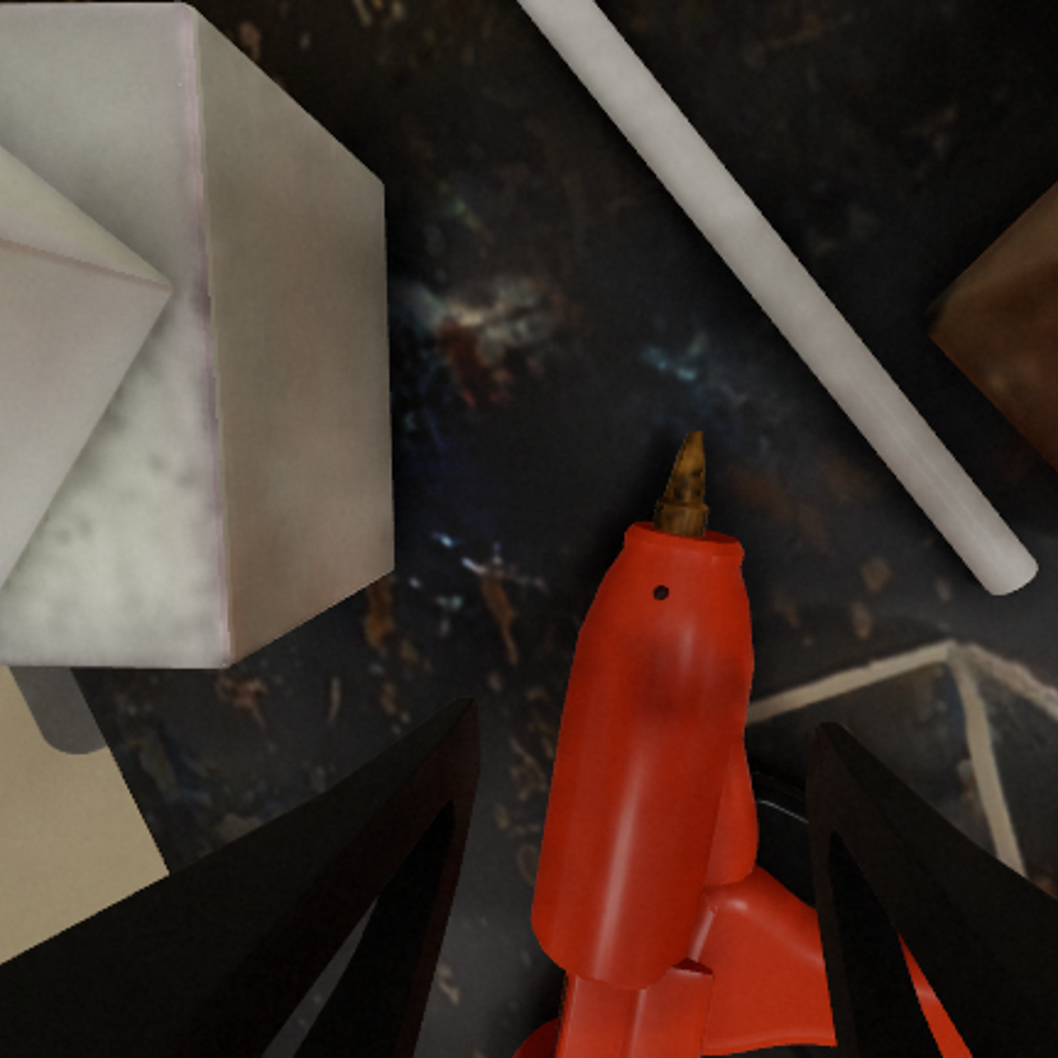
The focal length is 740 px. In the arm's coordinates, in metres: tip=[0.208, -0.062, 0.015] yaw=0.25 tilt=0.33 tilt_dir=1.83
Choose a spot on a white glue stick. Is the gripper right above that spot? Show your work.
White glue stick: at (753, 238)
Spot straight below the gripper: (645, 696)
Offset right in the picture ≈ 0.016 m
Offset up in the picture ≈ 0.082 m
Picture right, in the arm's axes = (cos(yaw), sin(yaw)) = (cos(0.25), sin(0.25)) = (0.969, 0.247)
Picture up, in the arm's axes = (-sin(yaw), cos(yaw)) = (-0.247, 0.969)
Move = offset right · picture right + offset up · picture up = 0.016 · (0.969, 0.247) + 0.082 · (-0.247, 0.969) = (-0.005, 0.083) m
New position = tip + move = (0.208, -0.062) + (-0.005, 0.083) = (0.203, 0.021) m
Length of the move = √((-0.005)² + 0.083²) = 0.083 m
Lined up (within 0.02 m)? 0.083 ≥ 0.02, so no
